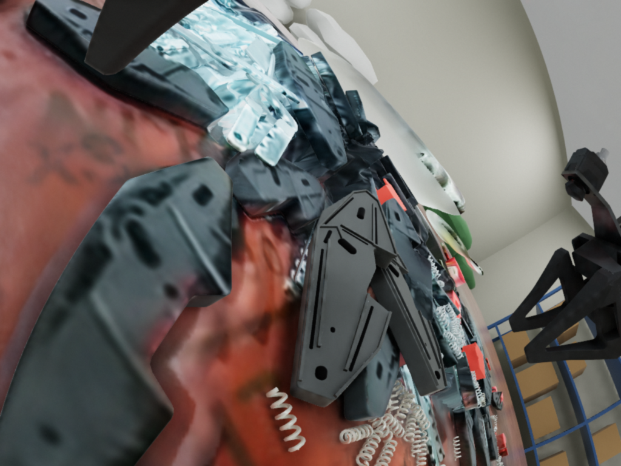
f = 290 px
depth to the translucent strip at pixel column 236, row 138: 121 mm
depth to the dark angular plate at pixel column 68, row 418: 29 mm
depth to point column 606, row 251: 132 mm
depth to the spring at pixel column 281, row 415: 75 mm
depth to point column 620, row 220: 145 mm
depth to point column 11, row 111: 46 mm
